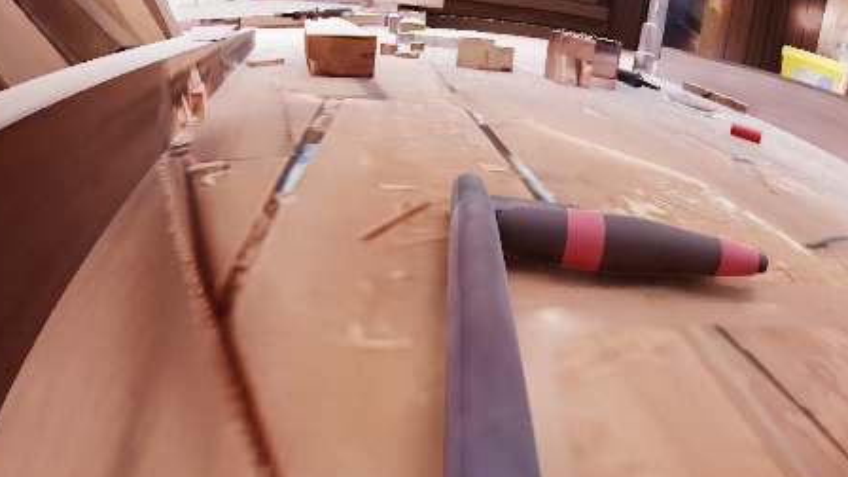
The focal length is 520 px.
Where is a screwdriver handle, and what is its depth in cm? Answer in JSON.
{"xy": [547, 241], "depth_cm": 22.1}
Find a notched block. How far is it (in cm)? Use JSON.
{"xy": [580, 52], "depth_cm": 77.4}
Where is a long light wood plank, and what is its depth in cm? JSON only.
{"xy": [330, 40], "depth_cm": 63.4}
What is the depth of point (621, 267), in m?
0.224
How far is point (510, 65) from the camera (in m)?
0.865
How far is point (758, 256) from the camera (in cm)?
22.4
